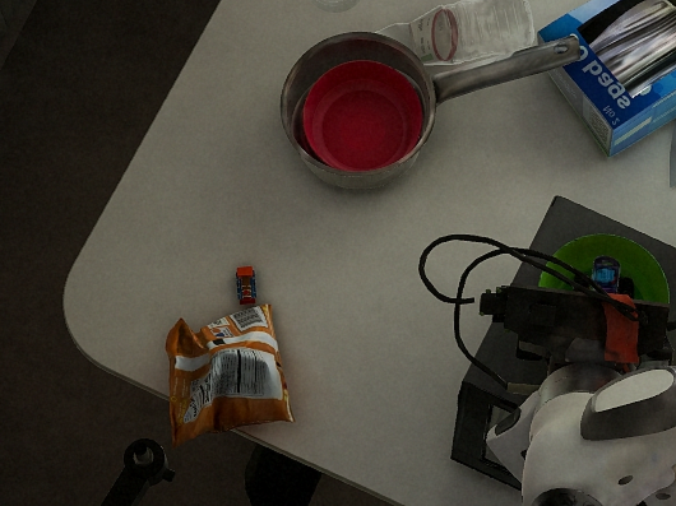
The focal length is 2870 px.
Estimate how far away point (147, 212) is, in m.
2.872
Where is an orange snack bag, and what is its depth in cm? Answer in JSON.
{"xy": [245, 368], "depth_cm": 276.7}
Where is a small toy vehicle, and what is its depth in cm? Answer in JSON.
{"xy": [248, 272], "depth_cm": 283.5}
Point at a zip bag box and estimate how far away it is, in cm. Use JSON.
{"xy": [666, 36], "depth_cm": 287.1}
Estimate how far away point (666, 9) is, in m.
2.892
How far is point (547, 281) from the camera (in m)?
2.611
